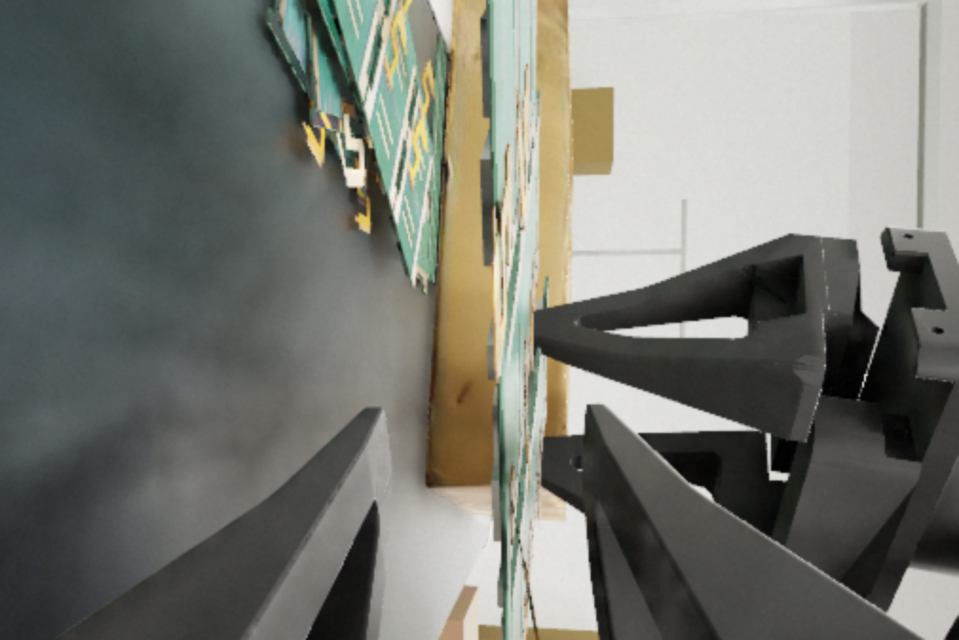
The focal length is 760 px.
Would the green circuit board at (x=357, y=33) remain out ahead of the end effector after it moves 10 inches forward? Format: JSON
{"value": false}
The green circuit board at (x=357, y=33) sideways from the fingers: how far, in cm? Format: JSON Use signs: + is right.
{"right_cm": -4.2}
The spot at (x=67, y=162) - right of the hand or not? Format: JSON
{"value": false}
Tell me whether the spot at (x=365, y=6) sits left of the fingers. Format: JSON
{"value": true}
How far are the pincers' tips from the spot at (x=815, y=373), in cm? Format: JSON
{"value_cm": 8.0}
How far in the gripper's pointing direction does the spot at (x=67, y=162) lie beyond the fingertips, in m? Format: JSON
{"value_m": 0.037}
